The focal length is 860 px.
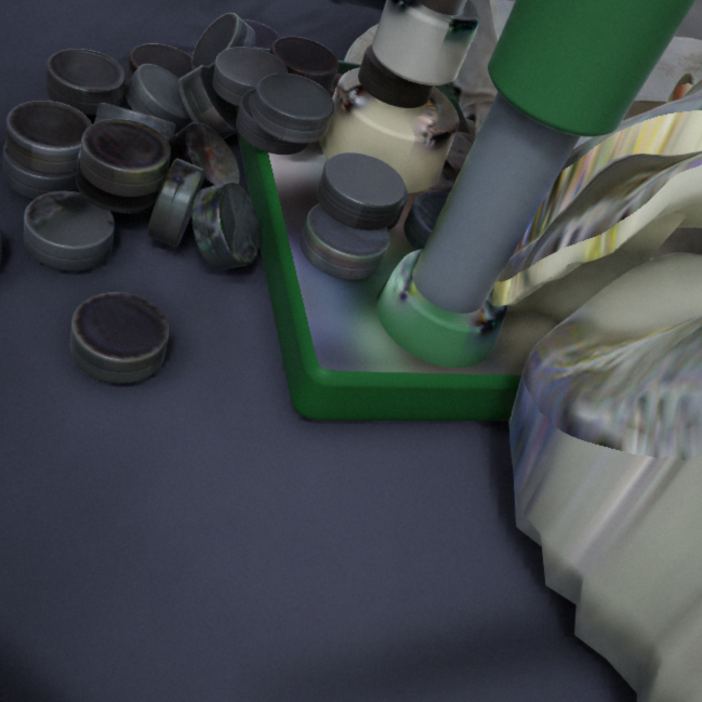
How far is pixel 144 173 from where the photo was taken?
32.3 cm

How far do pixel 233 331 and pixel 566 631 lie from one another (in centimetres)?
16.1

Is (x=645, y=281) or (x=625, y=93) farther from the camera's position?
(x=645, y=281)

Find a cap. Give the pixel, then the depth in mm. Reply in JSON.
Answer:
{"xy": [133, 340], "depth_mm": 299}

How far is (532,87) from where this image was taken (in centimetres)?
24.1

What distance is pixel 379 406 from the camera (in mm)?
314

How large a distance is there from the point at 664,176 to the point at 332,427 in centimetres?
14.1

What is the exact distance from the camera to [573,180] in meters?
0.294

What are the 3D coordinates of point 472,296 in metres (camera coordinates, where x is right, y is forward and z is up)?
(0.043, 0.305, 0.019)

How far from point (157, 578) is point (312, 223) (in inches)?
5.65

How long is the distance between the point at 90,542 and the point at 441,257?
0.147m

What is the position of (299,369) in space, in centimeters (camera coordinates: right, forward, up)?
(-1.8, 30.6, -0.7)

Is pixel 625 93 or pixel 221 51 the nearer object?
pixel 625 93

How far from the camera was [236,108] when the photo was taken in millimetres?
422

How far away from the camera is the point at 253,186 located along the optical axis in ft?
1.253

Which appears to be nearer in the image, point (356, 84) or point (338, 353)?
point (338, 353)

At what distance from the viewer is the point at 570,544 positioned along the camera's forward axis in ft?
0.854

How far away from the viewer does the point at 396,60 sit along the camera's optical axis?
34.7 centimetres
